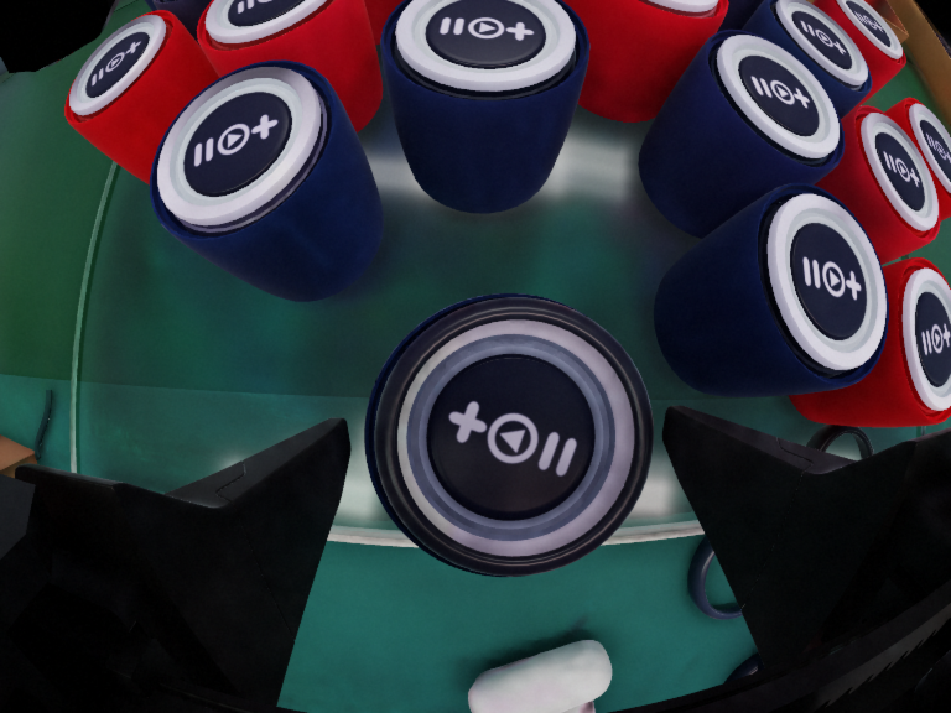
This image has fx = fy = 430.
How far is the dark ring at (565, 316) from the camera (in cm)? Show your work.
True size ≈ 7.6 cm
Edge pixels: (414, 535), (612, 337)
Size in the image = √((612 - 414)² + (535 - 337)²) = 280 px
Depth = focal length × true size / size in the image = 430 × 7.6 / 280 = 11.7 cm
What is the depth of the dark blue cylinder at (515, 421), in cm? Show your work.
True size ≈ 6.6 cm
Edge pixels: (515, 319), (515, 555)
Size in the image = 555 - 319 = 236 px
Depth = focal length × true size / size in the image = 430 × 6.6 / 236 = 12.0 cm
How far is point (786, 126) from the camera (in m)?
0.133
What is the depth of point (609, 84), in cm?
20.1
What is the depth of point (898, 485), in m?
0.038
